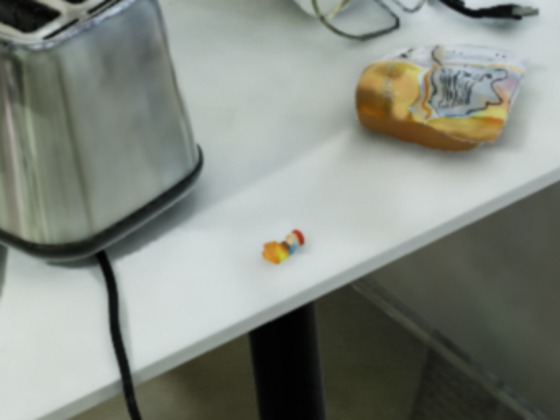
depth from camera for the orange snack bag located at (426, 91)
No need to be exact. Say it as you would aloud. One hundred sixty-seven centimetres
Identify whichever of the spot at (53, 279) and the spot at (503, 2) lies farther from the camera. The spot at (503, 2)
In terms of distance from the camera, does the spot at (319, 130) exceed the spot at (422, 371)? Yes or no? No
Estimate the camera's range to the spot at (9, 25). No need to be exact. Say it as you would aloud. One hundred fifty-seven centimetres
What's the 3D distance the orange snack bag located at (426, 91) to the spot at (422, 371)? No need to be exact. Say it as you would aloud. Ninety-six centimetres
What's the camera depth reading for the spot at (281, 255)? No need to be exact. Say it as you would aloud. One hundred fifty-four centimetres
Can you tell how far the spot at (68, 317) is from the camera? No need to be exact. Say it as you would aloud. One hundred fifty-one centimetres
